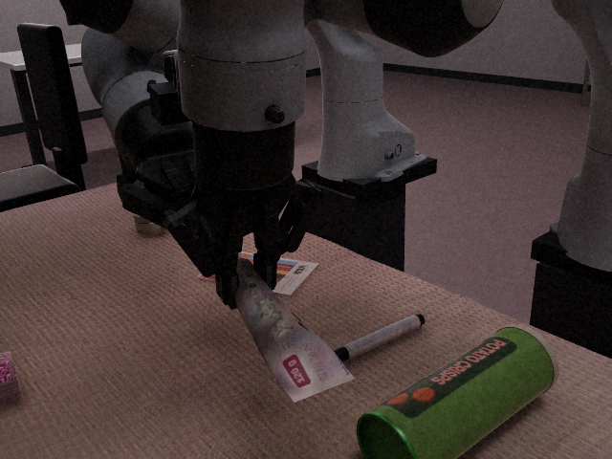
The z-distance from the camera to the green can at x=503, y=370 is 50.0 cm.
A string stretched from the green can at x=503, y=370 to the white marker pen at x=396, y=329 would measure 16.3 cm.
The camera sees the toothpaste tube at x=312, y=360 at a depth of 44.3 cm.
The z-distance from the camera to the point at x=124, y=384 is 60.7 cm.
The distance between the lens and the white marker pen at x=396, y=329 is 64.8 cm.
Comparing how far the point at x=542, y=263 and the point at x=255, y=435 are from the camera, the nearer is the point at x=255, y=435.
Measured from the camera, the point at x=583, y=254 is 74.8 cm away.
